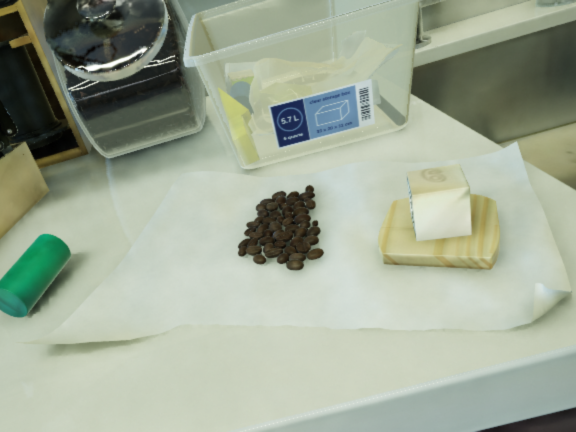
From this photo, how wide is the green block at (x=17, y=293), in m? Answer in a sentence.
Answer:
To fit around the green block at (x=17, y=293), the fingers should spread 0.029 metres.
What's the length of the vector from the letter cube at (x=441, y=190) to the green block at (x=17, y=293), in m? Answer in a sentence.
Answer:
In the real scene, the letter cube at (x=441, y=190) and the green block at (x=17, y=293) are separated by 0.273 metres, point to point.
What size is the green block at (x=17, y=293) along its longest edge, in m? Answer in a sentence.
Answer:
The real-world length of the green block at (x=17, y=293) comes to approximately 0.065 metres.
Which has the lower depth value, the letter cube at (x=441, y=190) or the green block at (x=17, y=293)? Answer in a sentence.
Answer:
In the depth comparison of the letter cube at (x=441, y=190) and the green block at (x=17, y=293), the closer one is the letter cube.
